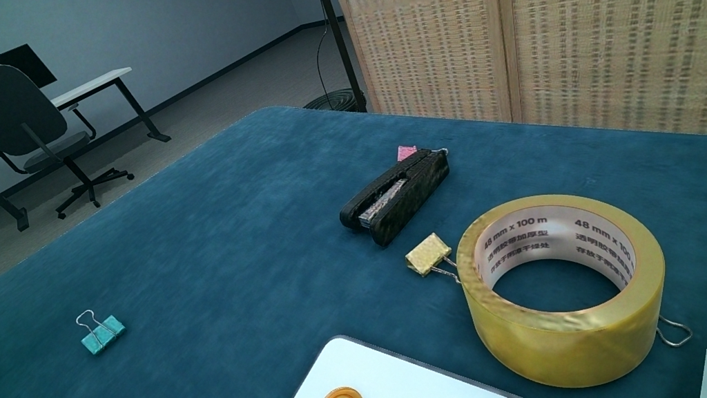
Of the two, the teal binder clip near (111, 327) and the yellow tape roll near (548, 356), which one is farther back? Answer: The teal binder clip
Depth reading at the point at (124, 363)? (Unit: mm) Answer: About 325 millimeters
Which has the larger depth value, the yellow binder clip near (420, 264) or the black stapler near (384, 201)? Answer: The black stapler
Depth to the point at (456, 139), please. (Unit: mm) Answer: About 424 millimeters
